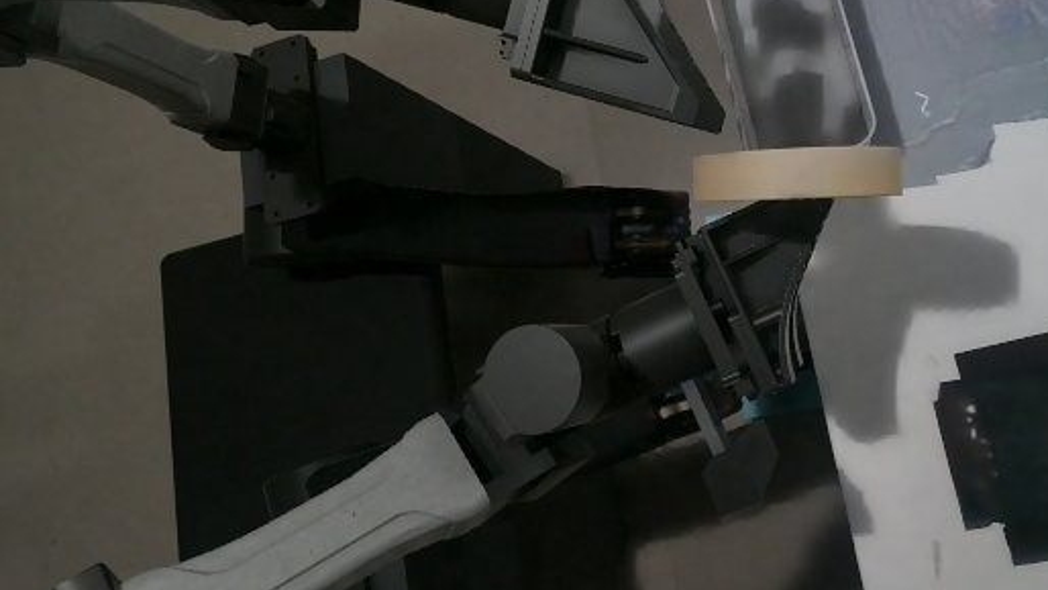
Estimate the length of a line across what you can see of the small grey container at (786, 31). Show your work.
Actual size ≈ 9.6 cm
Edges: (721, 58), (850, 26)
Apparent size = √((850 − 721)² + (58 − 26)²) = 133 px
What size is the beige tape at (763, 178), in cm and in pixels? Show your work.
Actual size ≈ 10.4 cm
Edges: (693, 176), (900, 170)
Apparent size = √((900 − 693)² + (176 − 170)²) = 207 px
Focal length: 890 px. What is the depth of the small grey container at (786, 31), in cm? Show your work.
Depth = focal length × actual size / apparent size = 890 × 9.6 / 133 = 64.2 cm
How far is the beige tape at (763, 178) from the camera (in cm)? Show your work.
Depth = focal length × actual size / apparent size = 890 × 10.4 / 207 = 44.7 cm
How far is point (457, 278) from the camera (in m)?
1.579
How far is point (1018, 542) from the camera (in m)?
0.600
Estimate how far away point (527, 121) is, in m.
1.596
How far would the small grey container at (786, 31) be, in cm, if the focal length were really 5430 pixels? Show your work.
Depth = focal length × actual size / apparent size = 5430 × 9.6 / 133 = 391.9 cm
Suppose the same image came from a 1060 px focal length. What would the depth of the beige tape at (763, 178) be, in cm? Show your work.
Depth = focal length × actual size / apparent size = 1060 × 10.4 / 207 = 53.3 cm
